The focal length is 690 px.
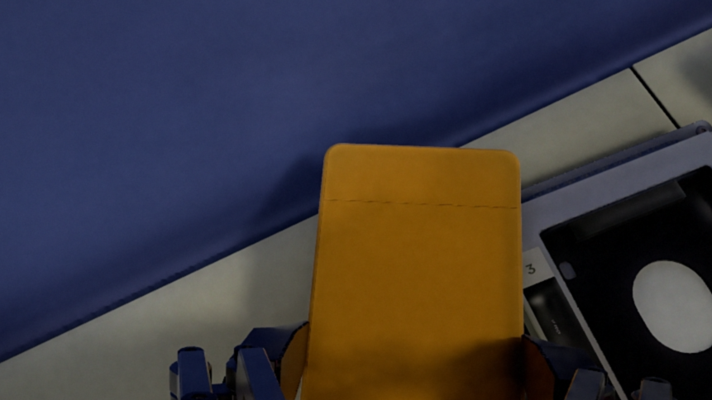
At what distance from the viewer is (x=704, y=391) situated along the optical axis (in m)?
0.24

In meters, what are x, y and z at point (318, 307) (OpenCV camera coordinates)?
(-0.012, 0.035, 0.226)

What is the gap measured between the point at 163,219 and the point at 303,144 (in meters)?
0.06

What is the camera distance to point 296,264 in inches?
11.58

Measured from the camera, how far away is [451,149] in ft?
0.81

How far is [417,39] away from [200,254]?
0.461 feet

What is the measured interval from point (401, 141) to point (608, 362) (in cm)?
12.4

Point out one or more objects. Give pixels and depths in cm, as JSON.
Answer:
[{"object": "hard disk drive", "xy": [673, 317], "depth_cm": 25.7}]

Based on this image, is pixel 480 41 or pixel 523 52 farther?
pixel 523 52

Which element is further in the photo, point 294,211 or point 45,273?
point 294,211

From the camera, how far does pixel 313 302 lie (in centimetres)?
22.7

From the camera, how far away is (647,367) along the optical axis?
248 millimetres

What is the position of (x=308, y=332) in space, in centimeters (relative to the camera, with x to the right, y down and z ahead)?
(-1.5, 4.3, 22.4)

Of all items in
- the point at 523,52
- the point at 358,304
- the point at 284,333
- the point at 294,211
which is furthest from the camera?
the point at 294,211

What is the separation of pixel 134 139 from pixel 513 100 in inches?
7.14

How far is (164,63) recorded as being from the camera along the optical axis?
19.4 centimetres

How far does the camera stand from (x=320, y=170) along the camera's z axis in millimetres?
295

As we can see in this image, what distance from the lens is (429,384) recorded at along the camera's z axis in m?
0.21
